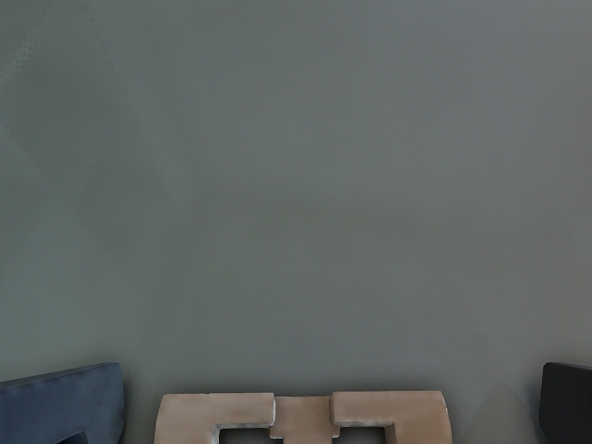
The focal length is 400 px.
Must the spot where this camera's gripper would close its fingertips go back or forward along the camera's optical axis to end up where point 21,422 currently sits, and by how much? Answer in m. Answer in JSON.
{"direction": "back", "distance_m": 0.030}

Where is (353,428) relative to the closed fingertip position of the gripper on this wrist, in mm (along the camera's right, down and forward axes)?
(5, 9, 2)

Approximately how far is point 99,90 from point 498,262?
0.139m

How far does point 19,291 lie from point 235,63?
0.101 m

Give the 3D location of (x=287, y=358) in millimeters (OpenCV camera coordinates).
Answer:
(-2, 32, 94)

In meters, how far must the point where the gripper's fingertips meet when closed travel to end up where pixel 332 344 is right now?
0.013

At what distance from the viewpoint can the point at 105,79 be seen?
5.64 inches

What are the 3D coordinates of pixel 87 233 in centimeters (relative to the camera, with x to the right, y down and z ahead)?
(-5.7, 0.3, 11.1)

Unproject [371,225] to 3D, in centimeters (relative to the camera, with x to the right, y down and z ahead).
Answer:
(2.1, 0.1, 11.3)

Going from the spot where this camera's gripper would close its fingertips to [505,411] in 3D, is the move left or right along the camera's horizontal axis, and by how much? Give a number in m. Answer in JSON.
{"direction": "right", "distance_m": 0.038}

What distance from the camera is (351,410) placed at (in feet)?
0.259

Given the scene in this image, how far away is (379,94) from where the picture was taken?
141mm

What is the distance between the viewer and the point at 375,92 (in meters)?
0.142

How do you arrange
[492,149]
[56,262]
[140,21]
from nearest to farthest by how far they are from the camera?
[56,262] → [492,149] → [140,21]

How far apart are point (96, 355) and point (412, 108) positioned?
0.391 feet

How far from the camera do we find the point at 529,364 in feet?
0.309

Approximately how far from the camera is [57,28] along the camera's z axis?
0.520 feet

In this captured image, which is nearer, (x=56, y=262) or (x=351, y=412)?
(x=351, y=412)

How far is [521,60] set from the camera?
0.498ft

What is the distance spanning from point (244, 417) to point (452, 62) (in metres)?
0.139

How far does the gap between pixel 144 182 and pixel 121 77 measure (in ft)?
0.162

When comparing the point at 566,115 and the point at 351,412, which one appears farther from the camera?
the point at 566,115

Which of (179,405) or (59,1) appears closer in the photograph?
(179,405)

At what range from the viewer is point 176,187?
11.9cm

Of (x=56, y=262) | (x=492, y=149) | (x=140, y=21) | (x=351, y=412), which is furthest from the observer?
(x=140, y=21)

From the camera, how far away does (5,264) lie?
0.346 ft

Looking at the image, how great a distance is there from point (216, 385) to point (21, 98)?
119 mm
